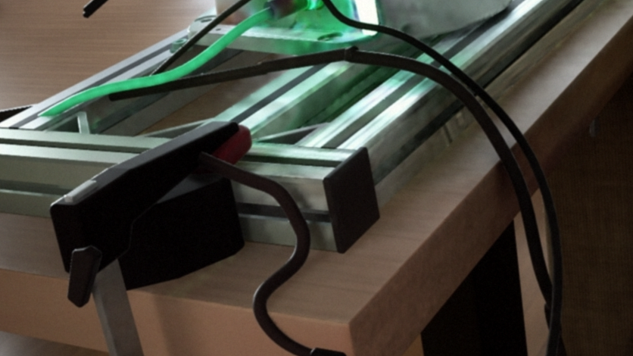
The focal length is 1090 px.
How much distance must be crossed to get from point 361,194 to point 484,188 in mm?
79

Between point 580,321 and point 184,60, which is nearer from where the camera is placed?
point 184,60

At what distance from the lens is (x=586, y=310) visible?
1287mm

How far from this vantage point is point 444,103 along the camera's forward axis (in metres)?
0.606

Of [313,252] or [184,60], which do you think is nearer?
[313,252]

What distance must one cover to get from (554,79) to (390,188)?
185 millimetres

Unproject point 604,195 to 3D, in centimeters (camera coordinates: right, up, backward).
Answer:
(32.4, -1.9, -122.0)

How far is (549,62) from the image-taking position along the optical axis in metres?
0.721

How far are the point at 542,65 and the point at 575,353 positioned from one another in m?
0.683

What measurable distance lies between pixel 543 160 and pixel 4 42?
1.963ft

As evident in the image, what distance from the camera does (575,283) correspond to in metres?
1.280

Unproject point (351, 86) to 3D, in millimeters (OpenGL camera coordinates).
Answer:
(22, 56, -666)

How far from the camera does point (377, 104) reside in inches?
23.04

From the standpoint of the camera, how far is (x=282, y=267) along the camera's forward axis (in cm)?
49.7

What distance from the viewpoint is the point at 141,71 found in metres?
0.724

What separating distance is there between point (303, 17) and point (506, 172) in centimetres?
19.0

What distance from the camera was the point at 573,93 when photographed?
0.681 meters

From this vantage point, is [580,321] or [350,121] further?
[580,321]

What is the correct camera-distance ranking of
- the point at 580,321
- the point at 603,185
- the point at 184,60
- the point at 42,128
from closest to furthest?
the point at 42,128 → the point at 184,60 → the point at 603,185 → the point at 580,321

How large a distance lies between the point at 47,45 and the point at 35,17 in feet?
0.435

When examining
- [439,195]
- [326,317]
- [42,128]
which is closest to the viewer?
[326,317]

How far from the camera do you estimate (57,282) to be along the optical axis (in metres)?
0.542

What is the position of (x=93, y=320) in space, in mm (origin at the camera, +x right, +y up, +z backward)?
(-110, -70, -540)
